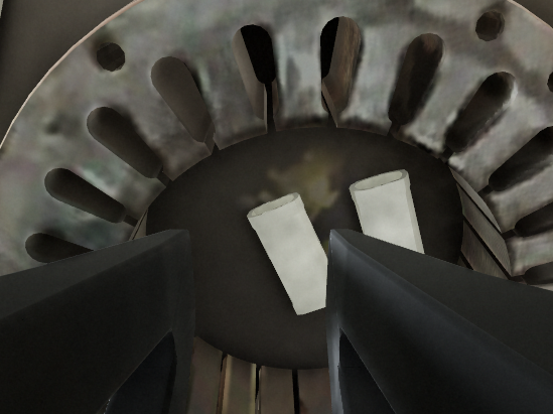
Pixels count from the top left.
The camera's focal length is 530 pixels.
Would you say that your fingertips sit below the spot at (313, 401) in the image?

no

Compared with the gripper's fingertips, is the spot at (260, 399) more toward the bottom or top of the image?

bottom

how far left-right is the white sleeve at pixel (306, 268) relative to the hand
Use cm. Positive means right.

+1.0

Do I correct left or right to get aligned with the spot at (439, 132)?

right

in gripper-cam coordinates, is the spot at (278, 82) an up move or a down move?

up

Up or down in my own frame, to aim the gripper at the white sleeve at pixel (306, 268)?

down

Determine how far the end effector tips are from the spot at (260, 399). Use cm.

7.5

